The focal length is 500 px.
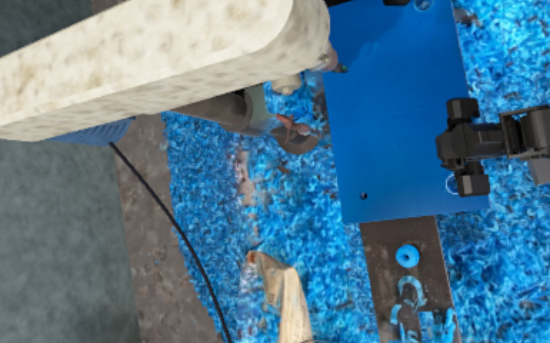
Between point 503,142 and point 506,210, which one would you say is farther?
point 506,210

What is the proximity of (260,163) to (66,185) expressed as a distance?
0.795m

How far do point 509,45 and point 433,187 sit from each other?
738 millimetres

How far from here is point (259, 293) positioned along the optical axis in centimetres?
176.4

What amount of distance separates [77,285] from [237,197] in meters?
0.695

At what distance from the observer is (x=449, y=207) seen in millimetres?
1138

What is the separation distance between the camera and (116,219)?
7.357 feet

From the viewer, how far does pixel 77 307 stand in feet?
6.417

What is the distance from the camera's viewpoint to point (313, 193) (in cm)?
185.4

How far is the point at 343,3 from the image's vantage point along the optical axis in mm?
1266

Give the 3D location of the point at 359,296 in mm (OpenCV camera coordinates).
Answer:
(296, 432, 1788)

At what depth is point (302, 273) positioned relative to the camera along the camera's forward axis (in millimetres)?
1893

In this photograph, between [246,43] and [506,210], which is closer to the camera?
[246,43]

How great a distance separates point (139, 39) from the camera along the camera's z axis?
792mm

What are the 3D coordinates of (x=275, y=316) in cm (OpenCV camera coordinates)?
(0.1, 49.2, 176.7)

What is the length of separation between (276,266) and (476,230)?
67.6cm
